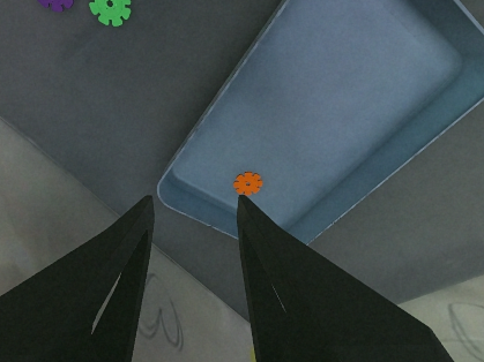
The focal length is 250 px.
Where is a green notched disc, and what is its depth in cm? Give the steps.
Position in the image: (106, 13)
Endpoints: (90, 2), (130, 2)
Apparent span = 130 − 90 = 40 px
Actual span ≈ 3.1 cm
Depth = focal length × actual span ÷ apparent span = 250 × 3.1 ÷ 40 = 19.4 cm
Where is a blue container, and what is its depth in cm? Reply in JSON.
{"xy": [307, 132], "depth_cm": 25.7}
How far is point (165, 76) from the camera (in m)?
0.23
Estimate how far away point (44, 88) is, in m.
0.23
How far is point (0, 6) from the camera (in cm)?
19.9
